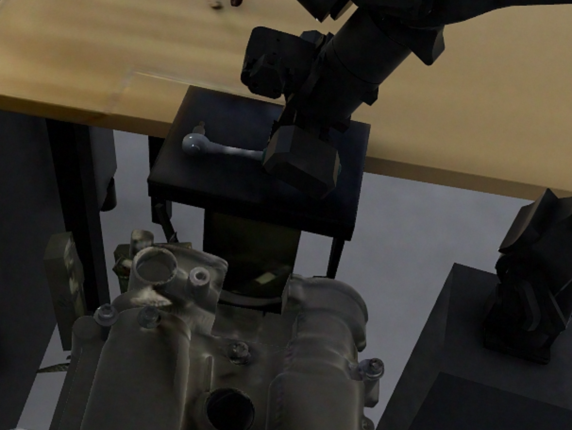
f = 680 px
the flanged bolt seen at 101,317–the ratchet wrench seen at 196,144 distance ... 324 mm
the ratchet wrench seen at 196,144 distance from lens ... 681 mm
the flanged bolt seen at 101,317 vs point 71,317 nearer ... the flanged bolt seen at 101,317
